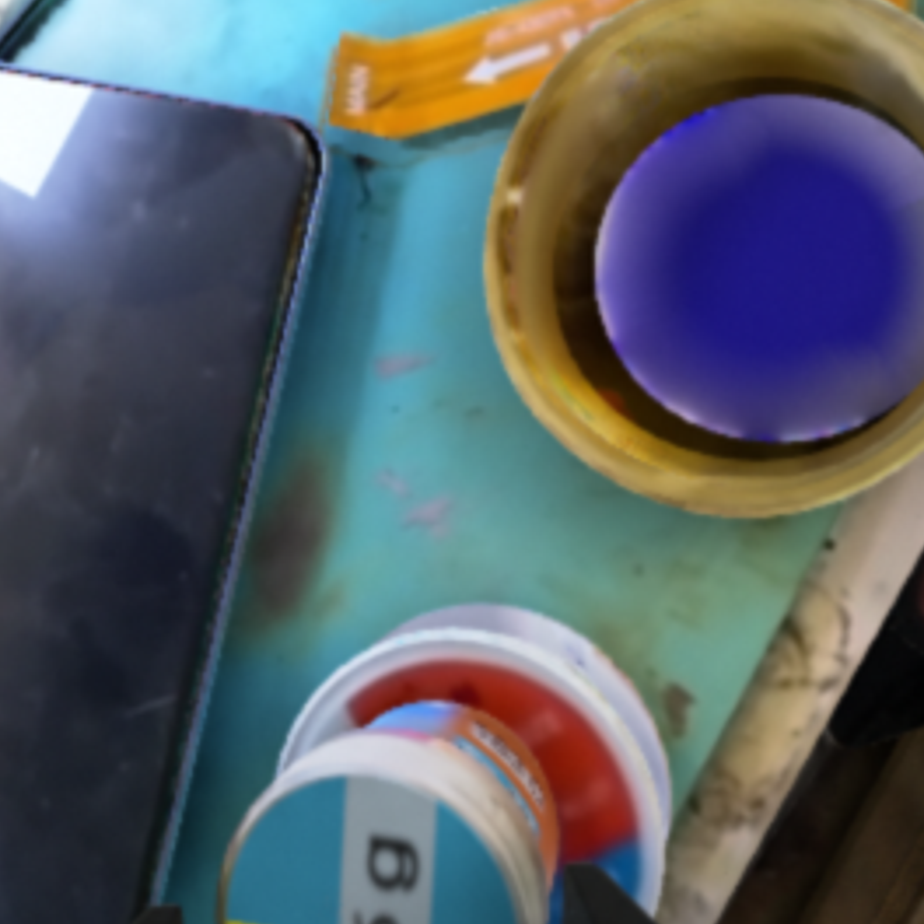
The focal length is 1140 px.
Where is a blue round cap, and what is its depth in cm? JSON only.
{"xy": [845, 278], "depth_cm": 15.6}
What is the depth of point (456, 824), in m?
0.126
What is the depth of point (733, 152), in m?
0.161
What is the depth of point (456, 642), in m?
0.164
